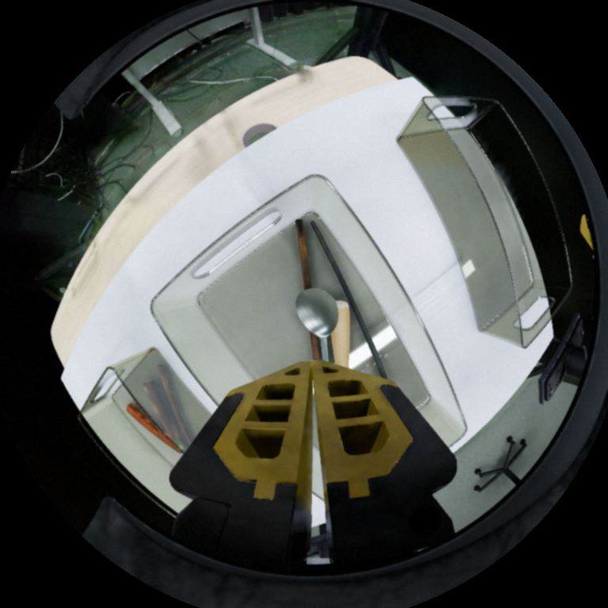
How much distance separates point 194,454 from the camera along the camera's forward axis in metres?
0.04

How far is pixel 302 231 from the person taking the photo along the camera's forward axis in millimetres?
193

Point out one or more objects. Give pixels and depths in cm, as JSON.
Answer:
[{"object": "brown wooden chopstick", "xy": [305, 264], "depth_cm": 19.6}, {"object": "black chopstick", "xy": [328, 253], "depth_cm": 19.7}, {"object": "steel spoon", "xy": [315, 310], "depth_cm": 19.4}, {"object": "utensil", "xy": [340, 334], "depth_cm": 19.3}, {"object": "smoky clear plastic bin", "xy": [486, 208], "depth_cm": 12.7}]

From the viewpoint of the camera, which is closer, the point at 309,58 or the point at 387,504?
the point at 387,504

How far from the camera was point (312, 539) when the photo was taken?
0.26 metres

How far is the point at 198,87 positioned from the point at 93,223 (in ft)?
3.17

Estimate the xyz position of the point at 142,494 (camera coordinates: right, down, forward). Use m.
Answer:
(-0.902, 1.061, 0.660)

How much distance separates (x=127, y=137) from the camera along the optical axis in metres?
0.73

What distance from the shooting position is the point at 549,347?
10.41 inches

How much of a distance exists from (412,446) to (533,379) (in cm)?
189.6

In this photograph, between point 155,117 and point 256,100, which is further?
point 155,117

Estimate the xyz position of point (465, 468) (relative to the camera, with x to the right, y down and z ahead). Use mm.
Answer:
(1176, 1193, 981)

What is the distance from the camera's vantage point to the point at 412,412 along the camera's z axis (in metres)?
0.05

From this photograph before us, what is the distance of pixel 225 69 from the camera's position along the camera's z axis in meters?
0.68

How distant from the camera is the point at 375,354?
0.675 feet

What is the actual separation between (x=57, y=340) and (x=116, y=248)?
0.28 m

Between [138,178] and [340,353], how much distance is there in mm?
1236

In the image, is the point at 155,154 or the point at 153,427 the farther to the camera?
the point at 155,154
